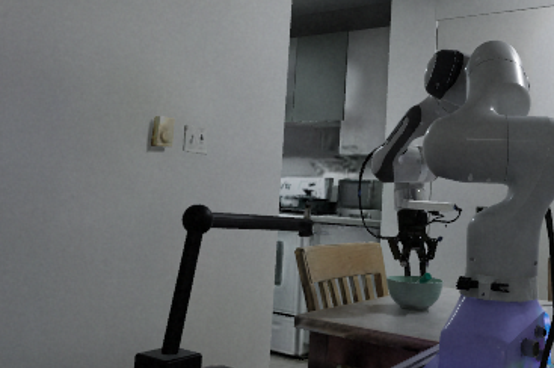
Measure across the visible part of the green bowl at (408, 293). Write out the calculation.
Actual size ≈ 13.0 cm
Edges: (389, 293), (440, 293)
Size in pixels = 440 - 389 = 51 px
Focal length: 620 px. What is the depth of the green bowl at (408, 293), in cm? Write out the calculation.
Distance = focal length · actual size / size in pixels = 620 · 13.0 / 51 = 158.0 cm
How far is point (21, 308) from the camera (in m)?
1.747
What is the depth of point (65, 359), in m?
1.858
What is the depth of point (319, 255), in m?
1.752
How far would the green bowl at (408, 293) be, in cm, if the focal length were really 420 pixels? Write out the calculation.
Distance = focal length · actual size / size in pixels = 420 · 13.0 / 51 = 107.1 cm
